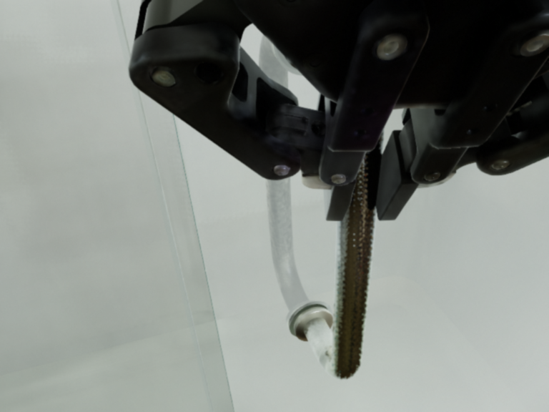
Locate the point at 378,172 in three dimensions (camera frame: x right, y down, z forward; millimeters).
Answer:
(43, -14, 160)

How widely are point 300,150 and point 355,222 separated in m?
0.064

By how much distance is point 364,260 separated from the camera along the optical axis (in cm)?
18.3

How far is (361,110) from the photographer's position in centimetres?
8.7

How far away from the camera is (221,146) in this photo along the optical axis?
107 mm

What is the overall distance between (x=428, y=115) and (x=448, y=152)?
13mm

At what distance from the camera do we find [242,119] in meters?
0.099

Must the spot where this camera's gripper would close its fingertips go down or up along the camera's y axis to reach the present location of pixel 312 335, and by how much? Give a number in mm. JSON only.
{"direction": "down", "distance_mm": 94}

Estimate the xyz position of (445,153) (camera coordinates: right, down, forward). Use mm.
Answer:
(49, -15, 111)

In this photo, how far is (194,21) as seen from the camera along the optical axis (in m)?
0.081

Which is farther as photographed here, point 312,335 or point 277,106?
point 312,335

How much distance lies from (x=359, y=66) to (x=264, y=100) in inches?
2.12

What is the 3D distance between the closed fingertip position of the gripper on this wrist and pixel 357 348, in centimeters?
9.7

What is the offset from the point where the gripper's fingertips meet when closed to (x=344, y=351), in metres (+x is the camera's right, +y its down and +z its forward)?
(0.003, 0.085, 0.050)

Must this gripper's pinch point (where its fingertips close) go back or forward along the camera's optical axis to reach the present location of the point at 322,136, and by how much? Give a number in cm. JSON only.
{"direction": "back", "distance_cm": 4.8}

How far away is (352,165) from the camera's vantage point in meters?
0.117

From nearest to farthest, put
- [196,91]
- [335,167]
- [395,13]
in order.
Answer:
1. [395,13]
2. [196,91]
3. [335,167]

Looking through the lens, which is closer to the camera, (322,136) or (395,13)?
(395,13)

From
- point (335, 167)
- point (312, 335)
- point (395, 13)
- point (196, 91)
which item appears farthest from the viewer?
point (312, 335)

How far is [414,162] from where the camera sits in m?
0.121

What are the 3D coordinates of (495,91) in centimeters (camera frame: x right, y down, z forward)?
(4.6, -2.4, 8.1)

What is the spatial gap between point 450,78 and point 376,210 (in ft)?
0.297

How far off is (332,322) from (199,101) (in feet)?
0.787

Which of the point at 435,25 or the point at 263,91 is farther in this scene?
the point at 263,91

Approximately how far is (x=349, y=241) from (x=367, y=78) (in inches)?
4.32

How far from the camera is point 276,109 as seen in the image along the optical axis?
0.122m

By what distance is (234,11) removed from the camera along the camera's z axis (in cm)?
7.8
